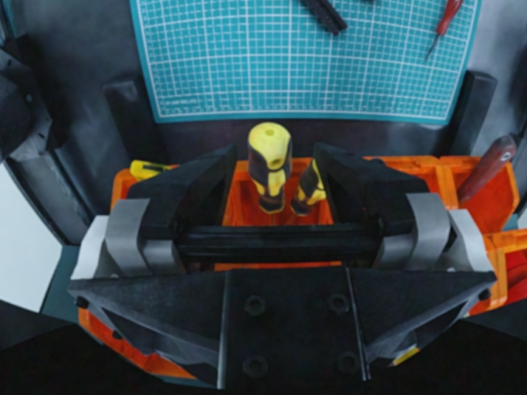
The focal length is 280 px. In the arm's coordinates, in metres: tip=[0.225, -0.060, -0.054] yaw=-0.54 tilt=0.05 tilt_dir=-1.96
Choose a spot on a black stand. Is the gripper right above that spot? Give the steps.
Black stand: pixel (131, 89)
Spot straight below the gripper: (274, 130)
Offset right in the picture ≈ -0.180 m
Offset up in the picture ≈ -0.018 m, ignoring height (the point only appears above the landing spot because of the viewpoint)
Picture right, in the arm's axes = (cos(yaw), sin(yaw)) = (cos(-0.54), sin(-0.54)) = (0.858, -0.514)
Picture up, in the arm's axes = (-sin(yaw), cos(yaw)) = (0.514, 0.858)
Move = offset right × picture right + offset up × picture up = -0.180 × (0.858, -0.514) + (-0.018) × (0.514, 0.858) = (-0.164, 0.077) m
Target = tip + move = (0.225, -0.060) + (-0.164, 0.077) = (0.061, 0.017) m
Length of the move = √((-0.164)² + 0.077²) = 0.181 m
Lined up (within 0.02 m)? 0.181 ≥ 0.02, so no
